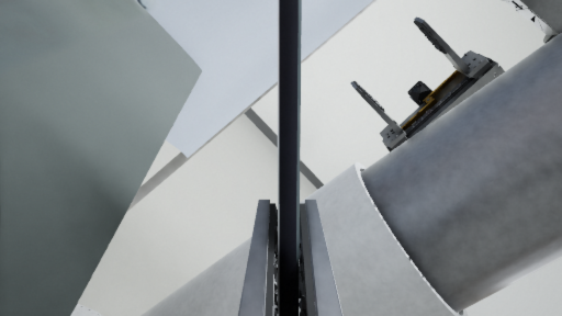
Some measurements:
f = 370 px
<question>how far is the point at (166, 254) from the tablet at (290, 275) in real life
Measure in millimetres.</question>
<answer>Just about 1400 millimetres.</answer>
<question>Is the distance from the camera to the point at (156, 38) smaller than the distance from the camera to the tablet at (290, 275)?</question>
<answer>No.</answer>
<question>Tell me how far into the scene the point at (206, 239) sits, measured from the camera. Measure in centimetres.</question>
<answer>It's about 166.4 centimetres away.</answer>
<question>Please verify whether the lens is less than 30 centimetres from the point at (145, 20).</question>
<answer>No.</answer>
